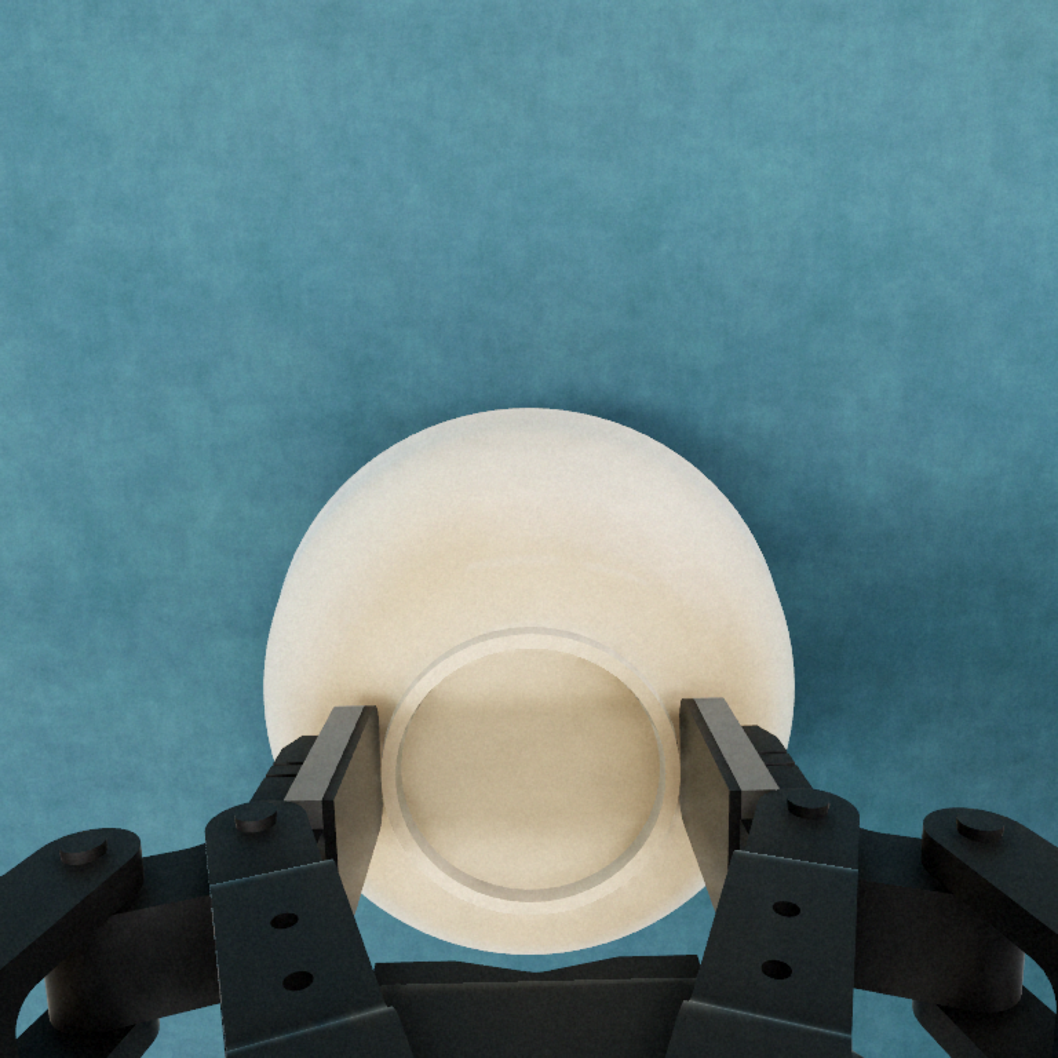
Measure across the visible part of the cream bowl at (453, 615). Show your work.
Real size ≈ 10.4 cm
Edge pixels: (384, 451), (682, 903)
Apparent size = √((682 − 384)² + (903 − 451)²) = 541 px
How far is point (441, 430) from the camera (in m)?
0.199
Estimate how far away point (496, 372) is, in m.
0.244
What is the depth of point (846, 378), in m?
0.245
